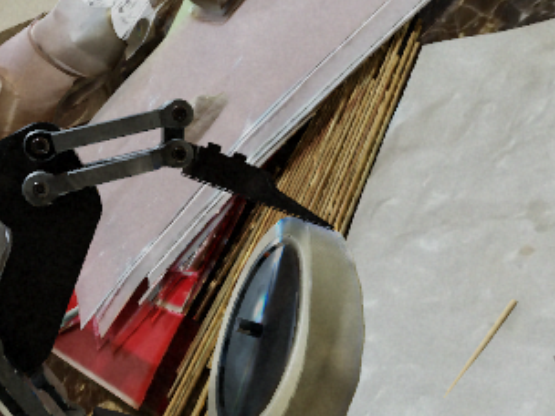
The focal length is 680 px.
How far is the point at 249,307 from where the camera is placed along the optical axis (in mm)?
281

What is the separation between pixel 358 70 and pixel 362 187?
0.353 feet

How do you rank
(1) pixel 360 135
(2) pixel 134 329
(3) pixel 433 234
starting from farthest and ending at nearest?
1. (2) pixel 134 329
2. (1) pixel 360 135
3. (3) pixel 433 234

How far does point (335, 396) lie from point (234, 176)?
80mm

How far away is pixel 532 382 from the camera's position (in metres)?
0.321

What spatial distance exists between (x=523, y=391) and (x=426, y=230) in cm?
11.6

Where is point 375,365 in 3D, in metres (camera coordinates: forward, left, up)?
(0.382, -0.054, -0.088)

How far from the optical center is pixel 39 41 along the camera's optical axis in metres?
0.764

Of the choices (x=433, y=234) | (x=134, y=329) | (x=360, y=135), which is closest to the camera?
(x=433, y=234)

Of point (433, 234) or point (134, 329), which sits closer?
point (433, 234)

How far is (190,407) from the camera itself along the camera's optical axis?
470 mm

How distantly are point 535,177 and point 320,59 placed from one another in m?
0.211

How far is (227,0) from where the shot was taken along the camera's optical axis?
2.221 feet

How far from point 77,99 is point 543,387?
74.0 cm

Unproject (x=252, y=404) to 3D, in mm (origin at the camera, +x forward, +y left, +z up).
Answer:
(242, 9, -70)

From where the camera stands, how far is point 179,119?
0.224 meters

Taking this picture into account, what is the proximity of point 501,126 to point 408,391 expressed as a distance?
168 millimetres

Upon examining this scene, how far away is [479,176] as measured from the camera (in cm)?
40.4

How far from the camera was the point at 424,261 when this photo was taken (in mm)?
398

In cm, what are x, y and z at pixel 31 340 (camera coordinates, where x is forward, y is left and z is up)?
(22.0, 8.0, -4.3)

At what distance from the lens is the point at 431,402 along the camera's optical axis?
1.141ft

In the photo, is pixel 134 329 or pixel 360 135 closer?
pixel 360 135
